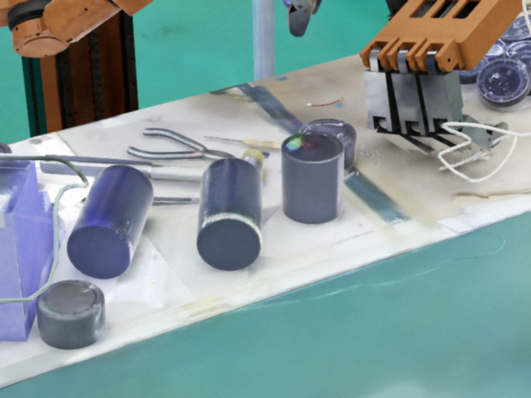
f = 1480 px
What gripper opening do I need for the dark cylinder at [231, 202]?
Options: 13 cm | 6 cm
6 cm
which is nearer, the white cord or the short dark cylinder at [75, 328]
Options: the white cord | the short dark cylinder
the short dark cylinder
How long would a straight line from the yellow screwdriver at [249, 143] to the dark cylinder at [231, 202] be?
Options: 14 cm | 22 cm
22 cm
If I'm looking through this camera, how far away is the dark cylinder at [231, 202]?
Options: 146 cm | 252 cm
146 cm
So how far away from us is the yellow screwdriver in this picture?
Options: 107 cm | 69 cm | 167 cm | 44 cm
167 cm
